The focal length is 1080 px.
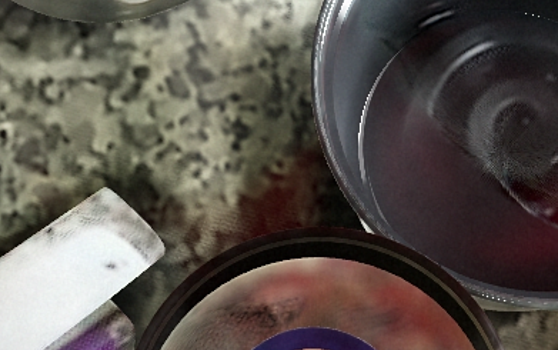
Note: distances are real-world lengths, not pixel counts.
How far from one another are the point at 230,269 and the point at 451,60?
0.18 meters

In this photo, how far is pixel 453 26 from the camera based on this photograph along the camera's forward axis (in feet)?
1.29

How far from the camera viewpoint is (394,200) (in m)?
0.38

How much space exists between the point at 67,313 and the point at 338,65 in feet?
0.37

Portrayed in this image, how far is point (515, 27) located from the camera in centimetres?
39.2

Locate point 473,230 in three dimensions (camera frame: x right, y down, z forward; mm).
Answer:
(67, 19, 372)

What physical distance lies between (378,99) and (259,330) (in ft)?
0.76

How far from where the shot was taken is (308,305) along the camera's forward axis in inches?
6.51

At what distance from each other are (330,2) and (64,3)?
0.10 metres

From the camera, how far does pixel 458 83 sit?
1.270ft

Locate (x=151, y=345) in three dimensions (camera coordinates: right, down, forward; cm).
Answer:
(-2.6, 3.5, 22.5)

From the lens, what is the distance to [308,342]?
0.14 metres

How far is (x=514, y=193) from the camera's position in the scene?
1.230 ft

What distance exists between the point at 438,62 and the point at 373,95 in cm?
2.7

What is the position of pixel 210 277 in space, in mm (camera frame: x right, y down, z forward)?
(-15, 22, 231)

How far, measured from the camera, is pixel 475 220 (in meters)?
0.37

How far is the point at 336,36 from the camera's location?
32.8 centimetres
